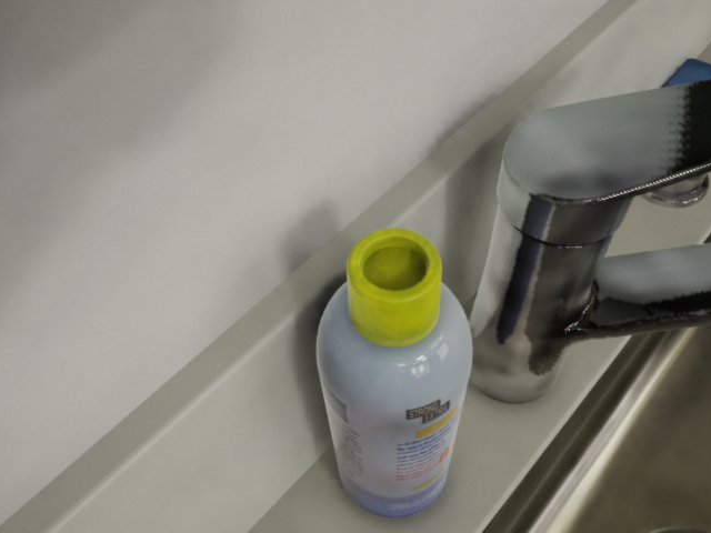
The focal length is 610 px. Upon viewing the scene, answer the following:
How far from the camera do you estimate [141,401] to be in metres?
0.227

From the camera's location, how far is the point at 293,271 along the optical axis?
260 millimetres

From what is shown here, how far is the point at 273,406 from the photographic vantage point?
27.9cm

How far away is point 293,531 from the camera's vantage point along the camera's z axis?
34.2 cm

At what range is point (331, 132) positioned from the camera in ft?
0.746

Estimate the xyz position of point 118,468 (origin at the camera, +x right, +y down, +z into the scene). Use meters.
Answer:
(-0.084, 0.071, 0.213)

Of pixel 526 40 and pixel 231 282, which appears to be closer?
pixel 231 282

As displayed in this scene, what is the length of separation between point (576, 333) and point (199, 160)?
21.9 centimetres

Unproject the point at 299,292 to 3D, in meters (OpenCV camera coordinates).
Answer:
(-0.023, 0.011, 0.254)

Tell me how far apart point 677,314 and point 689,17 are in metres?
0.292

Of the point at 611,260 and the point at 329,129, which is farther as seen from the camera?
the point at 611,260

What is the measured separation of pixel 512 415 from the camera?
37.7 centimetres

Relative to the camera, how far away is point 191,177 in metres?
0.185

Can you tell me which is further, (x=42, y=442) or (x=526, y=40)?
(x=526, y=40)

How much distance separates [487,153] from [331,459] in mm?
197

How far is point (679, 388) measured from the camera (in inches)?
21.02

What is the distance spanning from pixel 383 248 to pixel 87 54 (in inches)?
4.39

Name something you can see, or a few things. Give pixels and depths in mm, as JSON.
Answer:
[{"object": "bottle", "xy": [414, 398], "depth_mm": 222}, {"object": "faucet", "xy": [631, 144], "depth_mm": 249}]
